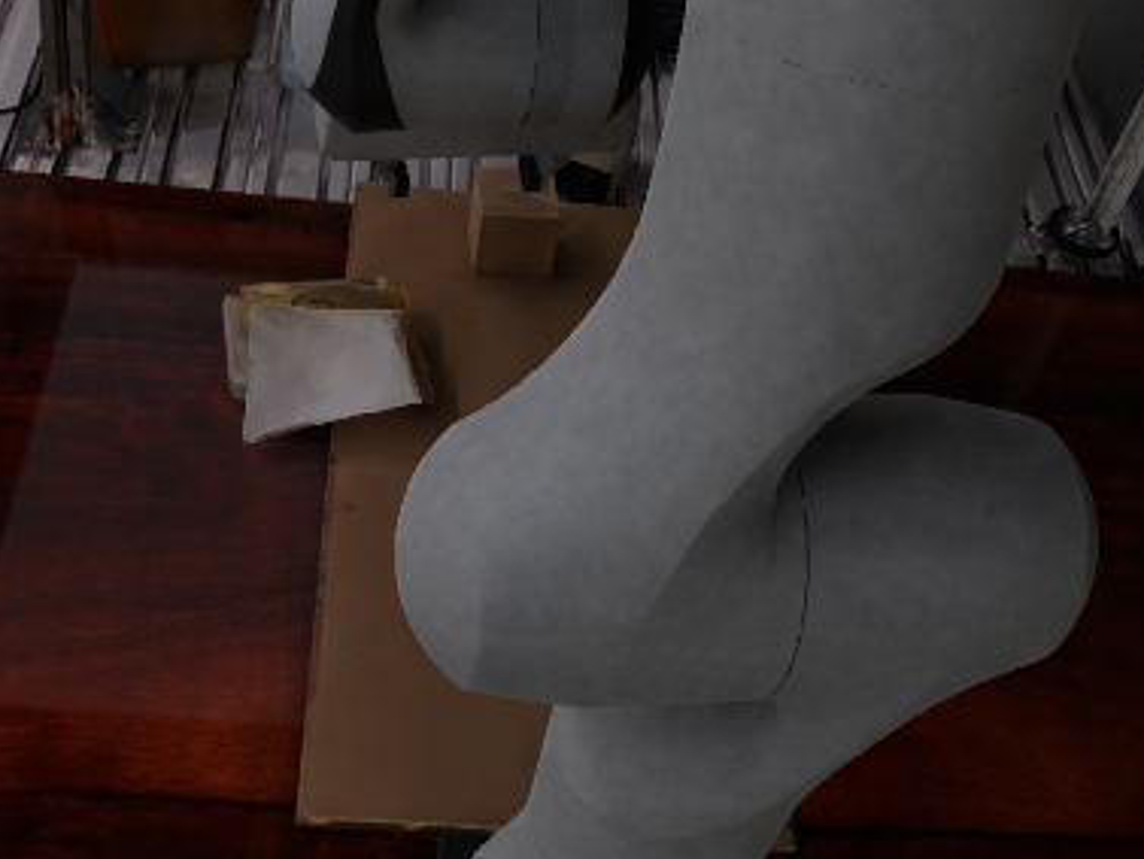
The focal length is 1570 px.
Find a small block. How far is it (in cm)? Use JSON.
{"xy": [502, 220], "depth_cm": 114.2}
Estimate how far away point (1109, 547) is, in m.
1.12
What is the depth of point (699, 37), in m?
0.44
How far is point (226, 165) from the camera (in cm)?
125.9
